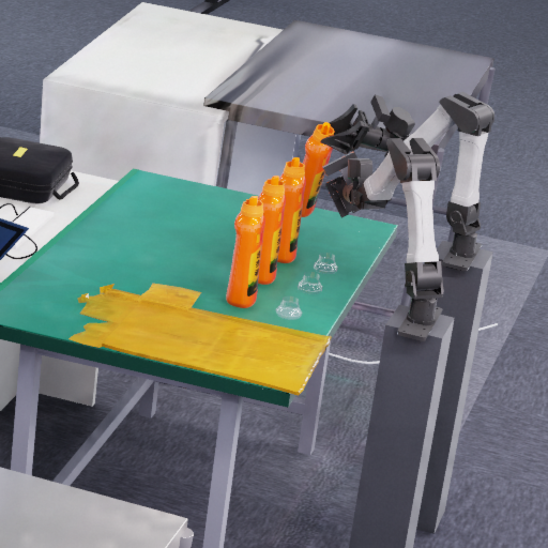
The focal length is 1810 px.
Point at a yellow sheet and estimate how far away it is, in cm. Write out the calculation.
Location: (284, 367)
Endpoints: (85, 304), (318, 360)
Size in pixels = √((318 - 85)² + (360 - 304)²) = 240 px
Actual size ≈ 58.8 cm
Depth = focal length × actual size / size in pixels = 1810 × 58.8 / 240 = 443.4 cm
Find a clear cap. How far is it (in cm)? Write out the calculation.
Location: (287, 309)
Endpoints: (281, 302), (301, 315)
Size in pixels = √((301 - 281)² + (315 - 302)²) = 24 px
Actual size ≈ 5.9 cm
Depth = focal length × actual size / size in pixels = 1810 × 5.9 / 24 = 445.0 cm
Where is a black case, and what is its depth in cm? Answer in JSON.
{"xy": [26, 177], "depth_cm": 495.6}
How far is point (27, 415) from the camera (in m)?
4.34
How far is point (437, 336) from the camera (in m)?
4.31
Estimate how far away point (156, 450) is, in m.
5.31
